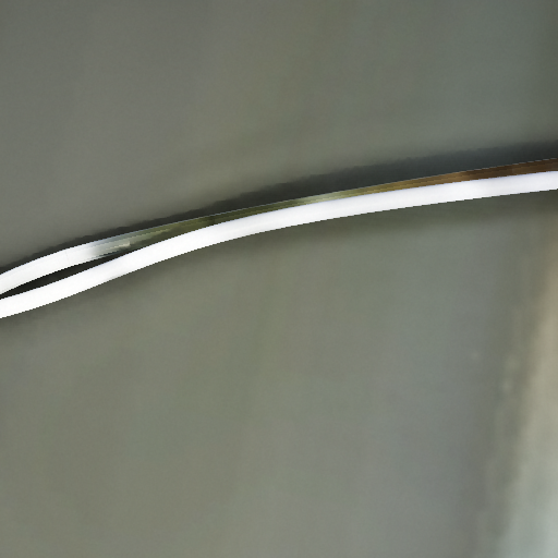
What's the depth to pixel (190, 64)? (Unit: metres) Answer: 0.29 metres
What's the distance to pixel (102, 140) from the camera position? (Unit: metres) Answer: 0.29 metres
Quick one: depth of pixel (89, 547)? (Unit: metres) Answer: 0.28 metres
Tell me how far into the scene pixel (348, 362) sits, measured from the camera. (Unit: metres) Answer: 0.29 metres
how far is pixel (443, 48) from pixel (348, 362) in real life
(Unit: metres) Answer: 0.09 metres
Is pixel (228, 126) more distant from the camera than 0.19 metres? (Y/N) Answer: Y
If I'm looking through this camera, how far away is pixel (443, 48)? (Unit: metres) Answer: 0.30 metres
